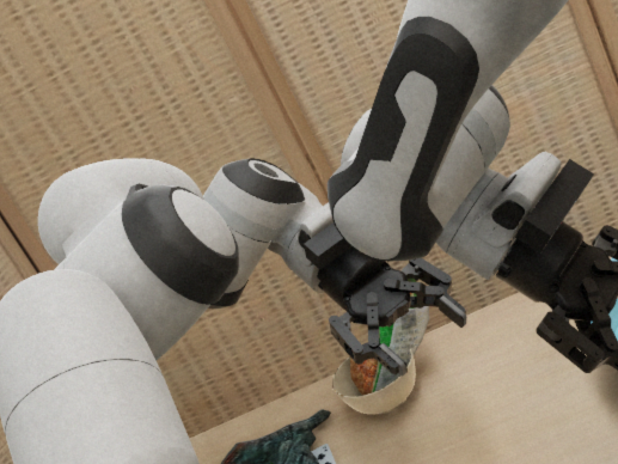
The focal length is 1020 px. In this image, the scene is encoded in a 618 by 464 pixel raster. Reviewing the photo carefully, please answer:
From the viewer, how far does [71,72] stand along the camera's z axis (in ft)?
5.31

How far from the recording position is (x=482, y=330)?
4.620ft

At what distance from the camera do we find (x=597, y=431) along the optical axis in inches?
44.68

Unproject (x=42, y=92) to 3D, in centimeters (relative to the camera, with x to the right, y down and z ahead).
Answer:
(-42.1, -22.0, 162.9)

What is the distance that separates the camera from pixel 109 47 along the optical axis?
1.61m

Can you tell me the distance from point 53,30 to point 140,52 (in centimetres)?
13.6

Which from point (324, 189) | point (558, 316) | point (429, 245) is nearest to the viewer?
point (429, 245)

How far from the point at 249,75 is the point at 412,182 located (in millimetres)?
922

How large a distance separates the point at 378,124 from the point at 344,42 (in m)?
0.91

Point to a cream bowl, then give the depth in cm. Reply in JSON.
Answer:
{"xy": [378, 398], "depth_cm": 130.4}

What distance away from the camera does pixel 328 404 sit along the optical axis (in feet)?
4.66

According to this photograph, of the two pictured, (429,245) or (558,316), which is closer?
(429,245)

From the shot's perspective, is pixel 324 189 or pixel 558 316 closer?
pixel 558 316

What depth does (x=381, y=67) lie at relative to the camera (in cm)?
164.0

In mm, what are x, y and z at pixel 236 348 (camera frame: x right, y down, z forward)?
(-131, 209, 1835)

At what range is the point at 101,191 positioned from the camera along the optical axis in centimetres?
85.5

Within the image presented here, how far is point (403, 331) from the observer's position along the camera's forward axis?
4.439 feet
